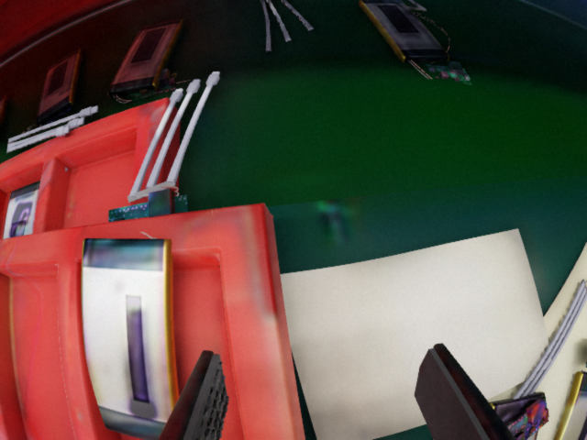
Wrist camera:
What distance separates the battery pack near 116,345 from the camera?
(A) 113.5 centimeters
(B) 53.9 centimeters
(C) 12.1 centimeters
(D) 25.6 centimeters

C

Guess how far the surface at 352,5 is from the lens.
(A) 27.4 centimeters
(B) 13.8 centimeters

A

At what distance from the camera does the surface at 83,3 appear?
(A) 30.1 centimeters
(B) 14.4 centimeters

A

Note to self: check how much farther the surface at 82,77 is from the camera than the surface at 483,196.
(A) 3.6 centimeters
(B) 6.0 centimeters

B

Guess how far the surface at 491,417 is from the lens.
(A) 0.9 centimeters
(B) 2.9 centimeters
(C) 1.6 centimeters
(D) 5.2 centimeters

D

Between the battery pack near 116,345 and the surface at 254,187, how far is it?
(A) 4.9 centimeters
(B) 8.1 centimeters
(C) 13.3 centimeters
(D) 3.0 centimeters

C

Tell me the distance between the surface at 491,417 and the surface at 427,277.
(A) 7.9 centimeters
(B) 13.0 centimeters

B

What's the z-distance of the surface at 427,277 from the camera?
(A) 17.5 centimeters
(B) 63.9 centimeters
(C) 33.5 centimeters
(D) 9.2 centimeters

A

